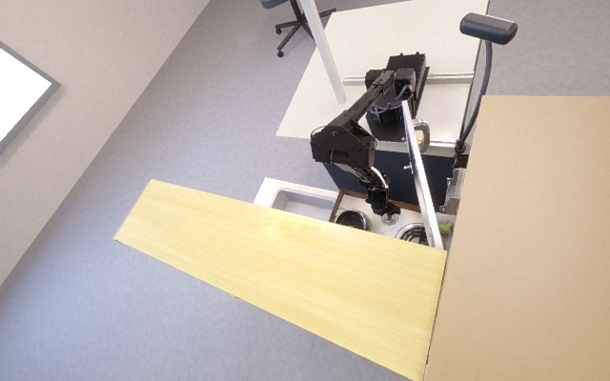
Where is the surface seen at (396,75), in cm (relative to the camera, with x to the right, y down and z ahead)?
(18.9, -23.8, 57.2)

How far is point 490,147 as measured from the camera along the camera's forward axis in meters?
0.361

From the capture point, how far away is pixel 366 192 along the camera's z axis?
125.1 cm

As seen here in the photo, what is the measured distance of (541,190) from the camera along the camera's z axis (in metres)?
0.317

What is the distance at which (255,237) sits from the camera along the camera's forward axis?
0.494m

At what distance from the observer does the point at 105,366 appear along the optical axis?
1.698 metres

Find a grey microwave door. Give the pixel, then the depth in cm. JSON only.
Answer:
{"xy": [413, 146], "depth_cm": 47.5}

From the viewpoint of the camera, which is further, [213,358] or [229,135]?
[229,135]

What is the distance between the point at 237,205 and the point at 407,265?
1.079 feet

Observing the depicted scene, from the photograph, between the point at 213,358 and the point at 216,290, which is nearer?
the point at 213,358

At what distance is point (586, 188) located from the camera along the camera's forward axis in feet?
0.990

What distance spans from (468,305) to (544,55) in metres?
1.967

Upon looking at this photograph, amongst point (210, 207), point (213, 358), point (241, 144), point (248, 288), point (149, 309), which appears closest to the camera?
point (248, 288)

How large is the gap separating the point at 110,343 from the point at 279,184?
167.7 cm

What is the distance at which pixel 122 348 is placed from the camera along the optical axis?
5.620ft

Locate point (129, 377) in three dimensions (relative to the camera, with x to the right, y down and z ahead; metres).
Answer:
(-1.022, 1.089, 1.602)

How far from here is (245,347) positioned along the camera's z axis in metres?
1.436

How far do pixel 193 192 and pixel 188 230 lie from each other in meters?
0.089
